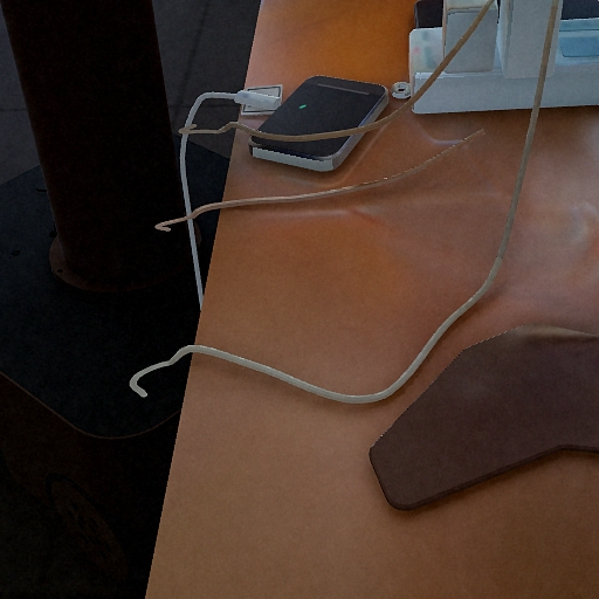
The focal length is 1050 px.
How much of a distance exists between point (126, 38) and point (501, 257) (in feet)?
2.225

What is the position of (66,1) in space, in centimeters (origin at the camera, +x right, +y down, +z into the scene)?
(-23.0, -29.3, 103.6)

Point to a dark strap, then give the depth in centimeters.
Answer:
[501,414], 45.0 centimeters

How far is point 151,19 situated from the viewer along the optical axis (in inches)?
44.08

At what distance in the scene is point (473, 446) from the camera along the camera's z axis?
437 millimetres

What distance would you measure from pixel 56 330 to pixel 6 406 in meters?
0.104

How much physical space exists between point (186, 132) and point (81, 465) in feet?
1.908

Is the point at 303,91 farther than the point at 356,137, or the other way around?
the point at 303,91

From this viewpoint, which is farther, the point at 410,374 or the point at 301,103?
the point at 301,103

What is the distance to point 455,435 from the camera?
442 mm

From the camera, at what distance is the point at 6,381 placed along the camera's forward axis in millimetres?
1167

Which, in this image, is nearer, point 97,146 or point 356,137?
point 356,137

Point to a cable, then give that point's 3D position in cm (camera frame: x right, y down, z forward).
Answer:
(452, 53), at (8.3, -13.3, 56.9)

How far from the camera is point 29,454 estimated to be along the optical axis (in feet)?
4.075

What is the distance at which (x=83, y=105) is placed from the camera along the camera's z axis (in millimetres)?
1109

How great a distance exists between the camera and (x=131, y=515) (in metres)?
1.159

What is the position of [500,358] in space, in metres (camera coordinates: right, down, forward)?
(0.091, 0.027, 0.478)

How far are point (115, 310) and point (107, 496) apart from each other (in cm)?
22.3

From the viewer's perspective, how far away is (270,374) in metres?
0.477
